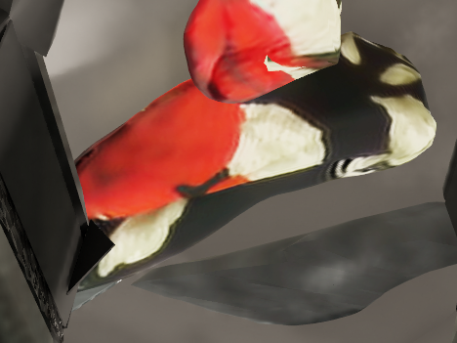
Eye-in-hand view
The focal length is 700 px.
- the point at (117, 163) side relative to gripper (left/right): left
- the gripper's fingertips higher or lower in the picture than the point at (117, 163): higher
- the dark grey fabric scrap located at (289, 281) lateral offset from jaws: right 0.1 in
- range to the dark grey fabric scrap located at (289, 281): 8.1 in
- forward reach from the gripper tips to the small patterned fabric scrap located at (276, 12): 0.8 in
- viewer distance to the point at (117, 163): 7.0 in
